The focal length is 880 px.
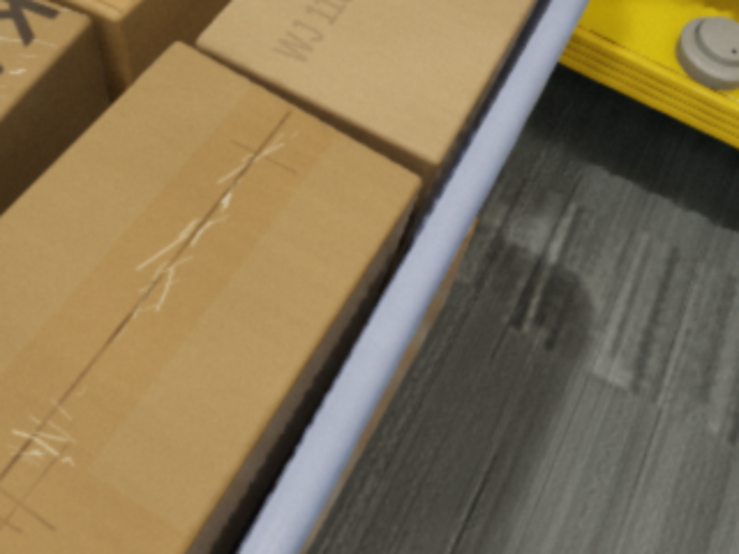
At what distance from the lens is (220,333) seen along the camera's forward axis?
1.307 feet

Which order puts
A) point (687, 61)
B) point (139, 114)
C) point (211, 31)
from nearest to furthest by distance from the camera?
point (139, 114), point (211, 31), point (687, 61)

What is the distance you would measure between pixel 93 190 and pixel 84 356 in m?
0.086

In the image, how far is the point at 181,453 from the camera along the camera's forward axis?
1.208 ft

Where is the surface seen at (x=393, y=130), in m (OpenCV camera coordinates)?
(0.014, -0.079, 0.480)

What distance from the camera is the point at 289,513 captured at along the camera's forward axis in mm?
371

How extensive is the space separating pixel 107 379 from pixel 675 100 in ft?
2.638

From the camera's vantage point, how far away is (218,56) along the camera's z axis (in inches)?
19.45

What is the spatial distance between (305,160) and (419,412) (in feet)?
1.836

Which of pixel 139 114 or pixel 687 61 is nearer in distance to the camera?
pixel 139 114

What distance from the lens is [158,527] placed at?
352 mm

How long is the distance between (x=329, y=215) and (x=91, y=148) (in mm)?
117

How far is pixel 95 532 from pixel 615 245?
891 mm

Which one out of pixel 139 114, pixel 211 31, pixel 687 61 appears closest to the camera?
pixel 139 114

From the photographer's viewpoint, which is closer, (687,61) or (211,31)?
(211,31)

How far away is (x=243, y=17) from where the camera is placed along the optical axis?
50.7 centimetres

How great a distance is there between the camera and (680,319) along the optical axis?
1.072 meters

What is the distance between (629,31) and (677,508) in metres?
0.547

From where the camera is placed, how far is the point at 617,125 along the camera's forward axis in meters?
1.227

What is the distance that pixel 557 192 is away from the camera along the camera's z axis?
1.151 metres

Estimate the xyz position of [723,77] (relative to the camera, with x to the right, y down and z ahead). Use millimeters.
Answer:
(394, -223, 949)

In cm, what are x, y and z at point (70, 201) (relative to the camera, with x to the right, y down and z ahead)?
(-13.6, -3.4, 42.1)
